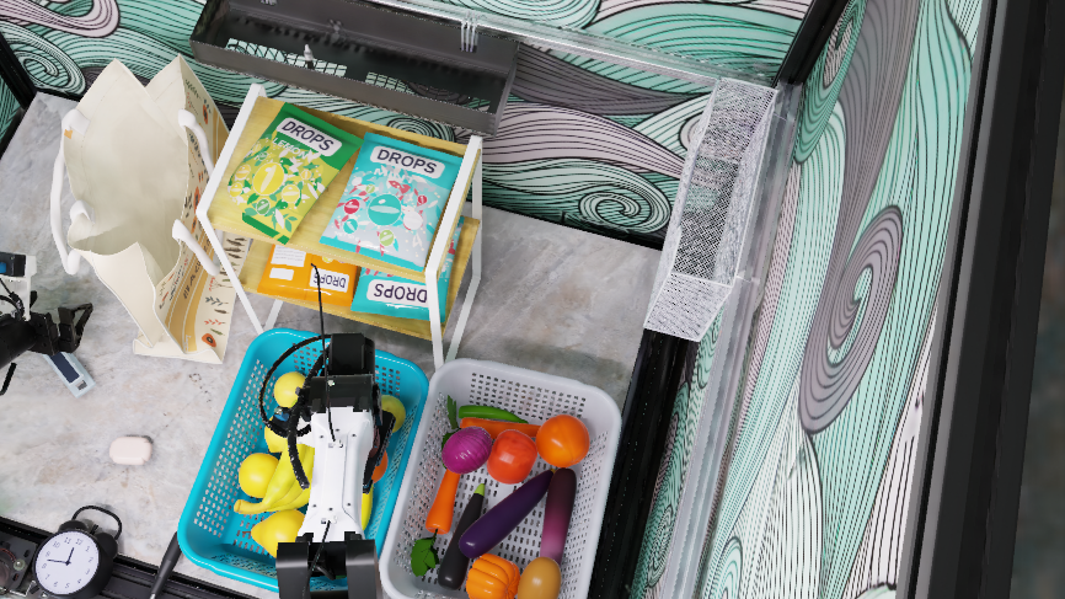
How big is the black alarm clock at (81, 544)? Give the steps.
Real size ~ 13.9 cm
Endpoints: (58, 598), (98, 506)
Size in the image = sqrt((98 - 58)**2 + (598 - 506)**2) = 100 px
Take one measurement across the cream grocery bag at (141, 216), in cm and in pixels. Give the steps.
Real size ~ 39.7 cm
Endpoints: (136, 77), (147, 355)
Size in the image = sqrt((147 - 136)**2 + (355 - 77)**2) = 278 px
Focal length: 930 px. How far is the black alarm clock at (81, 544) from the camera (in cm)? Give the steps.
Depth = focal length * real size / size in the image = 930 * 13.9 / 100 = 129.3 cm
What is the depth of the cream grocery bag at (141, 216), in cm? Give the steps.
Depth = focal length * real size / size in the image = 930 * 39.7 / 278 = 132.8 cm
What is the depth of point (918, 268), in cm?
56.0
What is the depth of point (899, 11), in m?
0.759
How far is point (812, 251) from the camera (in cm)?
83.2
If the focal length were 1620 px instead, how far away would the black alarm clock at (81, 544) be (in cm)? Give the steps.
Depth = focal length * real size / size in the image = 1620 * 13.9 / 100 = 225.2 cm
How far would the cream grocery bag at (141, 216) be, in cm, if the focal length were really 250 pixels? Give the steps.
Depth = focal length * real size / size in the image = 250 * 39.7 / 278 = 35.7 cm
